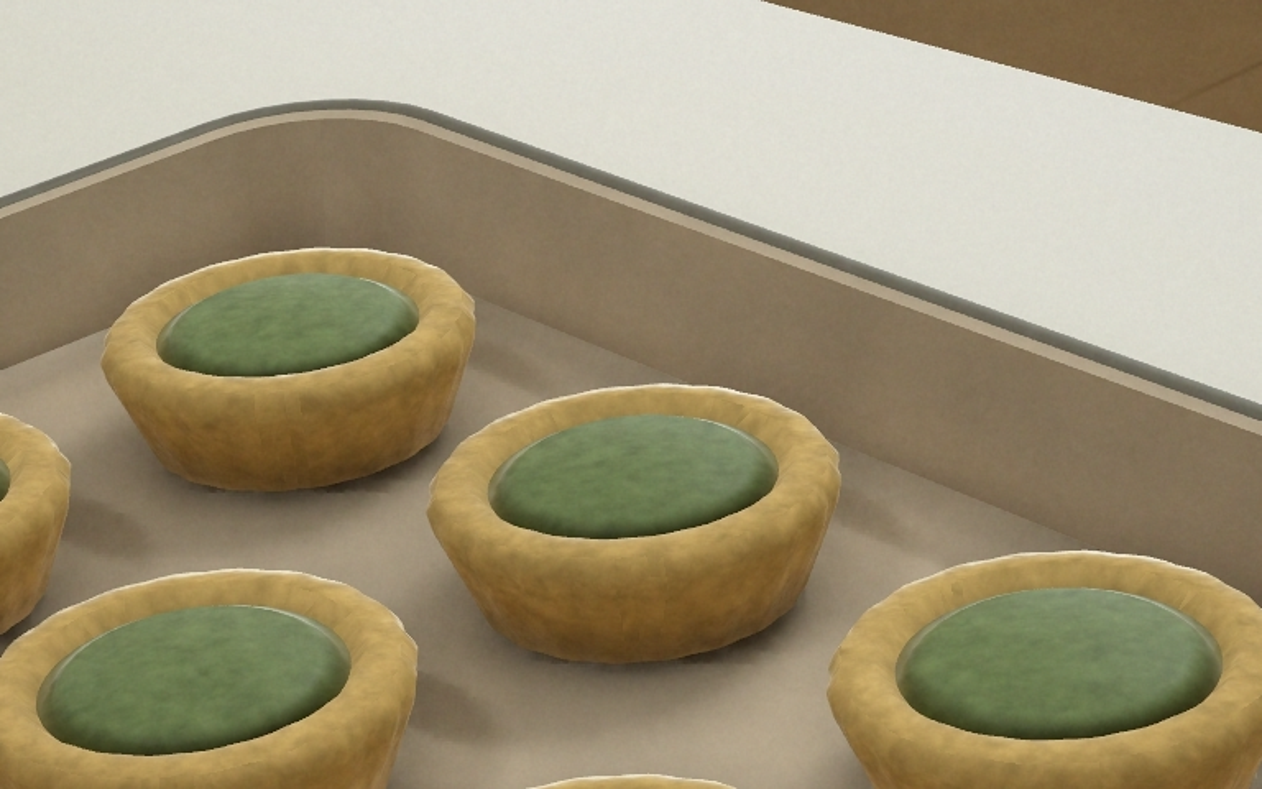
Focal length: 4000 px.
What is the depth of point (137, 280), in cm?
56.9
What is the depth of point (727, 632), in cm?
46.5
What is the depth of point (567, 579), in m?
0.457
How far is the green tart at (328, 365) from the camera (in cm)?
51.1
